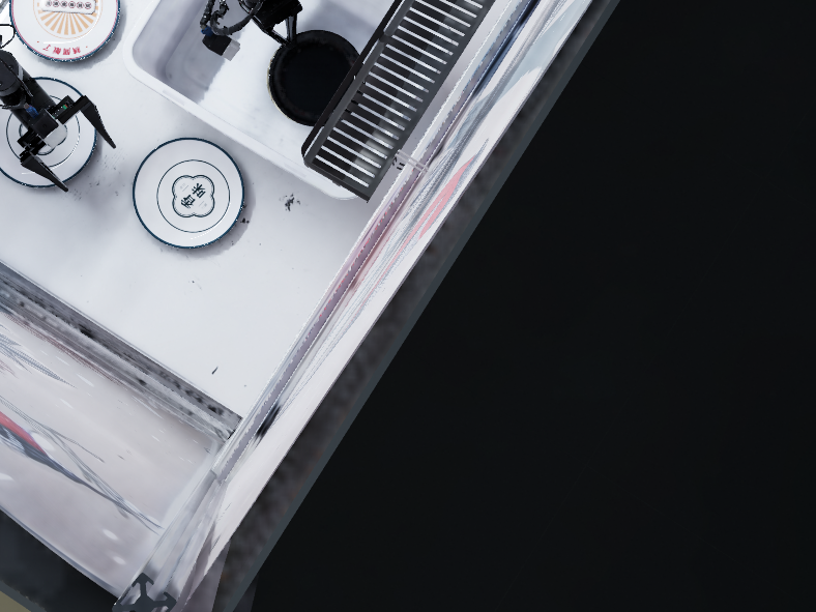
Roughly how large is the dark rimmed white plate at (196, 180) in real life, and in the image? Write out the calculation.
Actual span ≈ 17.9 cm
Edges: (188, 136), (188, 248)
Span in pixels = 248 − 136 = 112 px
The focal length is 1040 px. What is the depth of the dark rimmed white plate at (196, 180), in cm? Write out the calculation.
Depth = focal length × actual span / span in pixels = 1040 × 17.9 / 112 = 166.2 cm
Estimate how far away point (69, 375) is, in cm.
139.2
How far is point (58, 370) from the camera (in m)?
1.366
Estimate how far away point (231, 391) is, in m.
1.671
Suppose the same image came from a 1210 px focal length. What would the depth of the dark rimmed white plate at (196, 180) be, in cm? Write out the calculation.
Depth = focal length × actual span / span in pixels = 1210 × 17.9 / 112 = 193.4 cm
